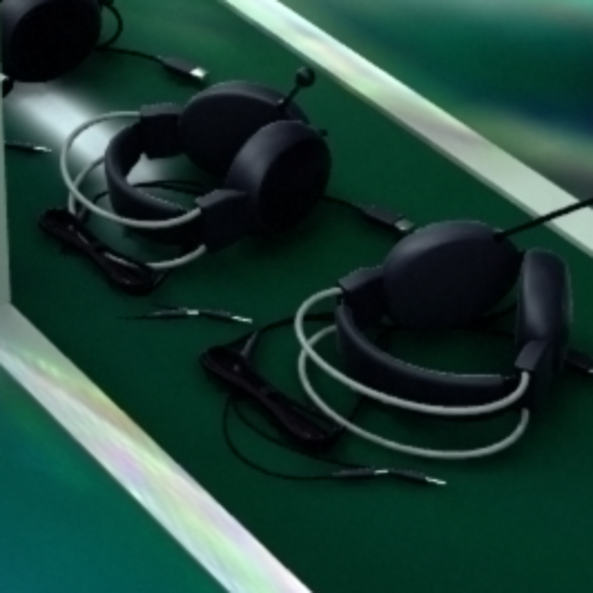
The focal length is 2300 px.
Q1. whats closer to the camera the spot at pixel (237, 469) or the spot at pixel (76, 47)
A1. The spot at pixel (237, 469)

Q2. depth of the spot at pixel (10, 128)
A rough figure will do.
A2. 1.8 m

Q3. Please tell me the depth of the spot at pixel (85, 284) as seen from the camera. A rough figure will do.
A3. 1.6 m

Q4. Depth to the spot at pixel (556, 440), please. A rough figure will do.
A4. 1.5 m

